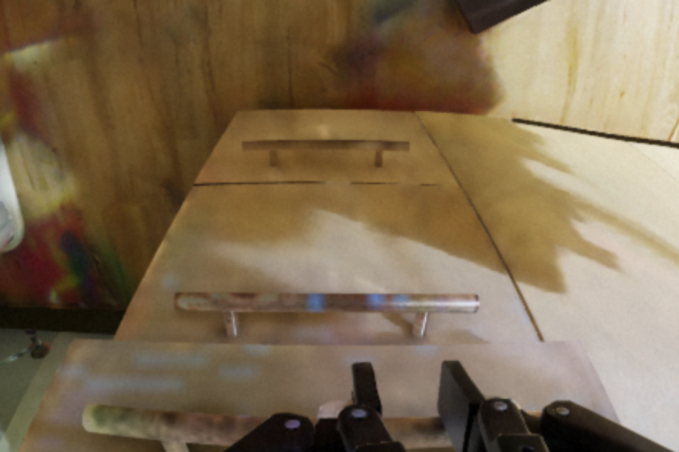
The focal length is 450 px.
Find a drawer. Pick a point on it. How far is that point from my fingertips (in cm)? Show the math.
Where the fingertips would meet: pixel (403, 383), depth ≈ 16.5 cm
Drawer: pixel (318, 143), depth ≈ 50.0 cm
Ahead = object depth - fingertip depth = 50.0 - 16.5 = 33.5 cm
Right of the fingertips ≈ -1.8 cm
Down from the fingertips ≈ -20.1 cm
Total distance = √(ahead² + right² + down²) = √(33.5² + (-1.8)² + (-20.1)²) = 39.1 cm
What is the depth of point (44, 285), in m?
1.108
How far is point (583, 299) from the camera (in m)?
0.316
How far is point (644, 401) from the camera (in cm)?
23.2
